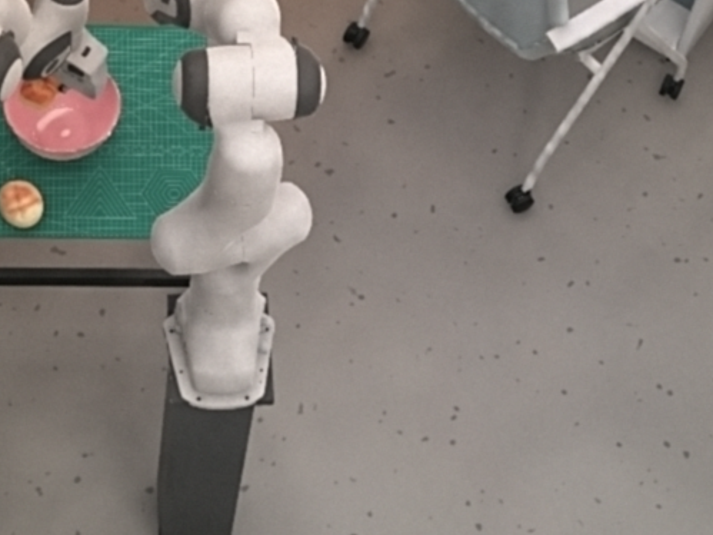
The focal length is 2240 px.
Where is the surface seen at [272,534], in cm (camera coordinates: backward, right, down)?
(-449.5, -16.9, 53.3)

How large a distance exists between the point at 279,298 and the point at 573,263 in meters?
0.65

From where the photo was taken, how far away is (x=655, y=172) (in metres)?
5.02

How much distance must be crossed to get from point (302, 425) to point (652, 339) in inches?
31.13

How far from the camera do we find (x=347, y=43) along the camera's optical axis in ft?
16.67

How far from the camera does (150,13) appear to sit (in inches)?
140.57

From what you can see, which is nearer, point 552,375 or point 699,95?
point 552,375

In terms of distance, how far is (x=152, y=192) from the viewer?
12.954 ft

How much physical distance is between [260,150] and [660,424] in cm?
175.3

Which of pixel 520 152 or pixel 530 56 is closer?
pixel 530 56

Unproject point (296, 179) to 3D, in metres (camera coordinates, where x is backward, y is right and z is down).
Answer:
(-4.903, -0.131, -0.192)

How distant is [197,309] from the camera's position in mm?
3654

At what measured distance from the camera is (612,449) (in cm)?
467.4

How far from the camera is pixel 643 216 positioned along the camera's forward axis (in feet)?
16.28

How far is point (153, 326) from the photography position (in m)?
4.69

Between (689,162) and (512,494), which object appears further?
(689,162)

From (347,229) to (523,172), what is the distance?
1.411 ft

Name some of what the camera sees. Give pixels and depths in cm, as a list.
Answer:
- round bun [19,199]: 385.7 cm
